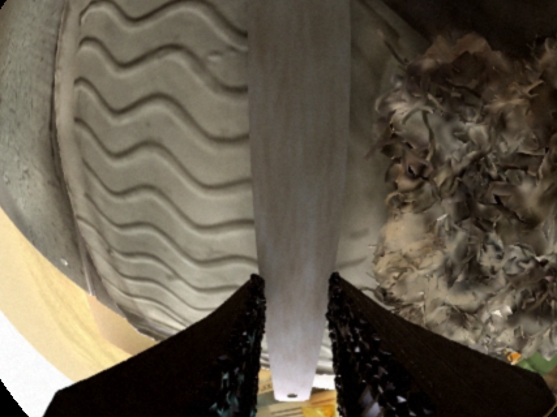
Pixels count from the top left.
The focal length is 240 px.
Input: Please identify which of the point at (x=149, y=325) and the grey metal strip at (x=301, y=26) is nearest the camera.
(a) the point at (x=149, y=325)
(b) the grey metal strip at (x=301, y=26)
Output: b
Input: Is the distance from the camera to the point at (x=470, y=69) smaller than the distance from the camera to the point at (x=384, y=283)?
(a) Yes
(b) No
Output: a
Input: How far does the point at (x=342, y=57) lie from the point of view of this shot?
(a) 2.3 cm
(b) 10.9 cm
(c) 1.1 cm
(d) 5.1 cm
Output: d
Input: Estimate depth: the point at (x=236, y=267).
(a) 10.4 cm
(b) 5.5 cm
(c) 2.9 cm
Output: a
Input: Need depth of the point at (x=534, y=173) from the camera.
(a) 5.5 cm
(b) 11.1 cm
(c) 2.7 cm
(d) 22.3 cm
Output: c
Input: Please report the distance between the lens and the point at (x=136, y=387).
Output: 2.3 cm
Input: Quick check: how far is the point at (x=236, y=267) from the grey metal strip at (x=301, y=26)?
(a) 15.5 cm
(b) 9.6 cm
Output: b
